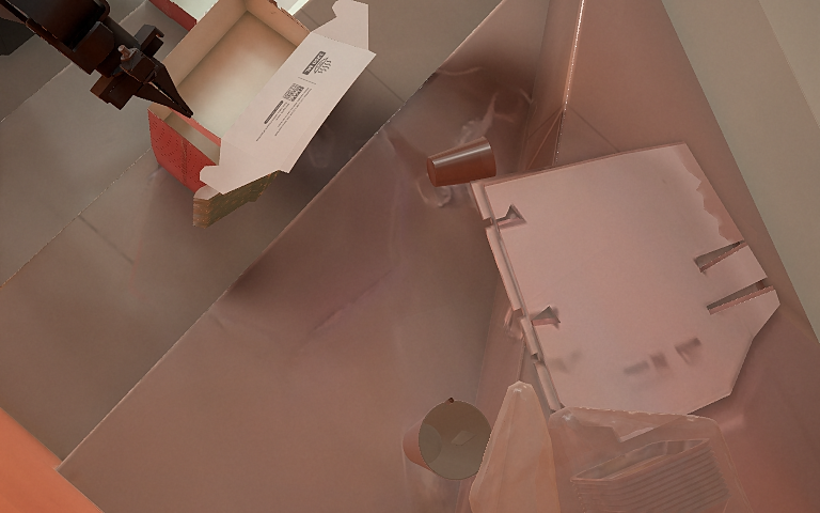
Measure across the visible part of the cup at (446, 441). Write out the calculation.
Real size ≈ 9.1 cm
Opposite edges: (431, 472), (467, 402)
Size in the image = √((467 − 431)² + (472 − 402)²) = 79 px
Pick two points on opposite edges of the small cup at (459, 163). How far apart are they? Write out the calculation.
Real size ≈ 9.8 cm
Opposite edges: (427, 171), (493, 155)
Size in the image = √((493 − 427)² + (171 − 155)²) = 68 px
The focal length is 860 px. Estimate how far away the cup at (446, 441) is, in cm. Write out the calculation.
Depth = focal length × real size ÷ size in the image = 860 × 9.1 ÷ 79 = 99.1 cm
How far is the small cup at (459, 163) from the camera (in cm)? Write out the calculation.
Depth = focal length × real size ÷ size in the image = 860 × 9.8 ÷ 68 = 123.9 cm
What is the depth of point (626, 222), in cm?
110.1
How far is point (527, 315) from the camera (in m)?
1.047
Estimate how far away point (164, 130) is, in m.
1.129
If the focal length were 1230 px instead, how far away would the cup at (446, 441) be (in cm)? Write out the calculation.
Depth = focal length × real size ÷ size in the image = 1230 × 9.1 ÷ 79 = 141.7 cm
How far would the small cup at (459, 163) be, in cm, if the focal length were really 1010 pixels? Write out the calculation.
Depth = focal length × real size ÷ size in the image = 1010 × 9.8 ÷ 68 = 145.6 cm
